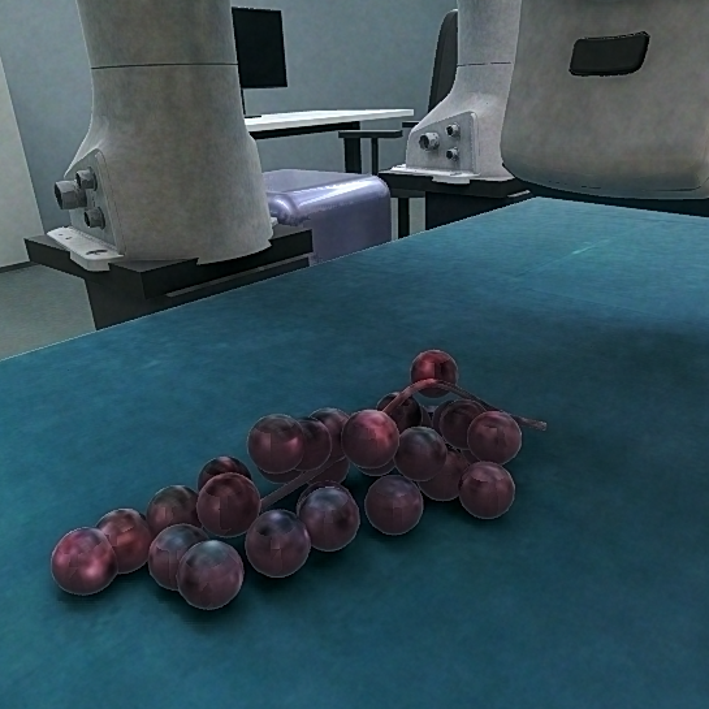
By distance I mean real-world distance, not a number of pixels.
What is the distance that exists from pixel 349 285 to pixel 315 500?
296mm

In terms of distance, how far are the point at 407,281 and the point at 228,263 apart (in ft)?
0.486

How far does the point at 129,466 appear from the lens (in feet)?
0.821

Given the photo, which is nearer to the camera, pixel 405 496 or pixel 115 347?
pixel 405 496

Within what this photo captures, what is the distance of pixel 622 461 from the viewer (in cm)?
23.7

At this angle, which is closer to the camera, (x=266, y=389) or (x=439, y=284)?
(x=266, y=389)

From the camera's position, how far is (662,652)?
157 mm

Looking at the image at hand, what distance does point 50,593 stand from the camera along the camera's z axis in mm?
187

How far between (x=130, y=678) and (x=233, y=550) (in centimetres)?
3.9

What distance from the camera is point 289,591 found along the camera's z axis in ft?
0.601

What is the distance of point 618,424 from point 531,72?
5.83 inches

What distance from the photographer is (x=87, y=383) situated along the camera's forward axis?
0.326 meters

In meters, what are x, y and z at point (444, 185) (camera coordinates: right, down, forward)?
(0.121, -0.227, 0.846)

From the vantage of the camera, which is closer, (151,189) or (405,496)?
(405,496)

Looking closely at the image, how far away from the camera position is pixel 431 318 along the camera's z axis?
0.393 meters

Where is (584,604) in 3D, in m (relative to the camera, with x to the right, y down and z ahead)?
(0.064, 0.070, 0.173)

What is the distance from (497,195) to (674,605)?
689mm

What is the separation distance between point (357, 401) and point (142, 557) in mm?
129

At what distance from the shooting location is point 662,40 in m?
0.158

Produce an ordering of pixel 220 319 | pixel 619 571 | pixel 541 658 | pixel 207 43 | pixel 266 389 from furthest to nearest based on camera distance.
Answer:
1. pixel 207 43
2. pixel 220 319
3. pixel 266 389
4. pixel 619 571
5. pixel 541 658

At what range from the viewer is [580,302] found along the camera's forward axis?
1.338ft

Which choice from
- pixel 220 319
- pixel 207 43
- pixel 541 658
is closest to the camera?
pixel 541 658

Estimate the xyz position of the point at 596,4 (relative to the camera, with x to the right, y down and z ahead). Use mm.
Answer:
(65, -95, 171)
